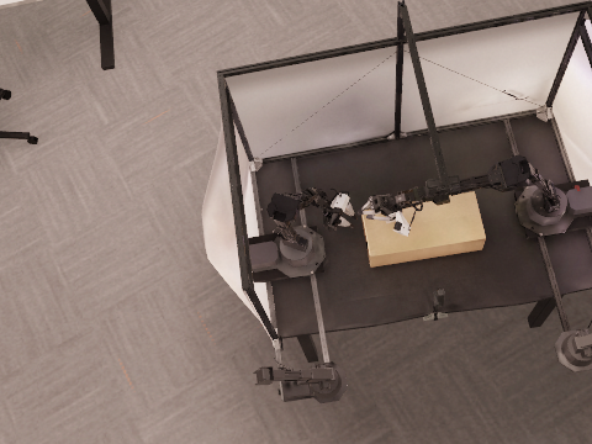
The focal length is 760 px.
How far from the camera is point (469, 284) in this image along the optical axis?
2803 millimetres

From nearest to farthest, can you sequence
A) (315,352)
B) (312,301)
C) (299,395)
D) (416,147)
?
(299,395)
(312,301)
(416,147)
(315,352)

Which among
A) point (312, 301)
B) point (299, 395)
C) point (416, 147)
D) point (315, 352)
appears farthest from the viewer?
point (315, 352)

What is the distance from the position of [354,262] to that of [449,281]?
0.355 meters

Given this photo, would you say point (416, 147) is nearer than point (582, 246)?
No

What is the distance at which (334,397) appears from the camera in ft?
8.770

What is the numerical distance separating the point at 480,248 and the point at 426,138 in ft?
1.664

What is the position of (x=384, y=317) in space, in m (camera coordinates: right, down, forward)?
(0.322, 0.350, 2.790)

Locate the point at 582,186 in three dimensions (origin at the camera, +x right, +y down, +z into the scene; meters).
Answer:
(1.058, -0.130, 2.854)

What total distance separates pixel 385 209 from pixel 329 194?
0.473 meters

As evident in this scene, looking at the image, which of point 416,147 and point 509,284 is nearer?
point 509,284

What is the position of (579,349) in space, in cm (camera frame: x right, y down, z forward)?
(92.3, 41.7, 252.1)

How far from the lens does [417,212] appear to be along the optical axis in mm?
2797

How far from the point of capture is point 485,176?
252.4 centimetres

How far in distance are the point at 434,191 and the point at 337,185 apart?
0.566 metres

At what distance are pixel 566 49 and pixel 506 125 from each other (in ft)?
1.404

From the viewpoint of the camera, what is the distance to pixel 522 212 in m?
2.838

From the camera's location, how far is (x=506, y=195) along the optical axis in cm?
291.8

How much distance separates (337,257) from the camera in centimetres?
289.8

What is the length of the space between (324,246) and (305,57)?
0.785 meters

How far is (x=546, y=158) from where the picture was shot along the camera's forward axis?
9.700 ft

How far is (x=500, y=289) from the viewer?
278.4cm

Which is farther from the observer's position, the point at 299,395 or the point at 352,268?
the point at 352,268
